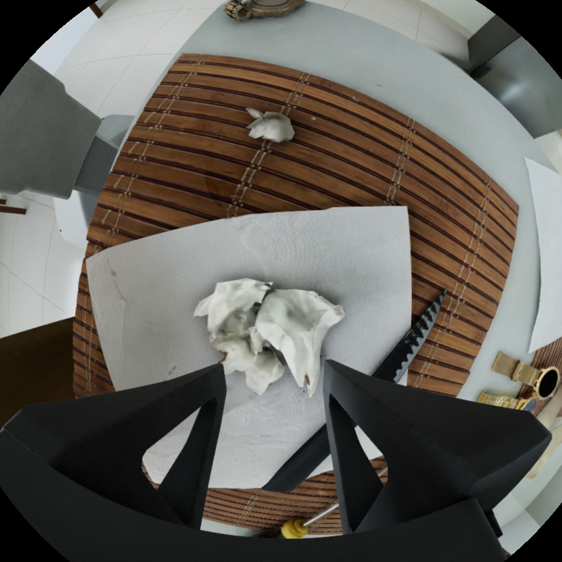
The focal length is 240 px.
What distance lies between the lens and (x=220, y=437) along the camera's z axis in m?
0.14

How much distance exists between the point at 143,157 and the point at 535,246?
0.35 meters

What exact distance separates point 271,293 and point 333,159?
0.09 m

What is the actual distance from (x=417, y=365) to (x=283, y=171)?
6.07 inches

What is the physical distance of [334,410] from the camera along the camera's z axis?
72mm

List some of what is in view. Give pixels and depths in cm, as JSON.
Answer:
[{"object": "gold mesh band watch", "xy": [524, 373], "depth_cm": 15.1}, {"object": "white paper towel", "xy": [556, 296], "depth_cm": 14.0}, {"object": "black serrated knife", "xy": [291, 480], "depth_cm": 13.2}, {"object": "small off-white jagged fragment", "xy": [276, 122], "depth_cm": 11.3}, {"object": "crumpled off-white chunk", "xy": [300, 326], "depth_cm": 12.1}]

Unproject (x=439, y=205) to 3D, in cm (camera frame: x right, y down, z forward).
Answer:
(10.5, -5.2, 13.0)

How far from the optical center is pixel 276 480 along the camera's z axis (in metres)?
0.13

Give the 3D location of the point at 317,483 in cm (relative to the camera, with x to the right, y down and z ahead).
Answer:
(3.1, 17.3, 15.1)

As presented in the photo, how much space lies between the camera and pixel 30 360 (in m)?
0.22

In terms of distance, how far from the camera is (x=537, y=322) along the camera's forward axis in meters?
0.14

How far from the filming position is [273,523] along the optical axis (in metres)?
0.16

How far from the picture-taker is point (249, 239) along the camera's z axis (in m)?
0.13

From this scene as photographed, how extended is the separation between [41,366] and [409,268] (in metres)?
0.52

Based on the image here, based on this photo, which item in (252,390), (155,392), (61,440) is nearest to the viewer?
(61,440)

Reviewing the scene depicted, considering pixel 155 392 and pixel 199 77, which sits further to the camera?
pixel 199 77

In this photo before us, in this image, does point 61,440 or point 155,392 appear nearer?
point 61,440

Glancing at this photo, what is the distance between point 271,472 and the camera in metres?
0.14
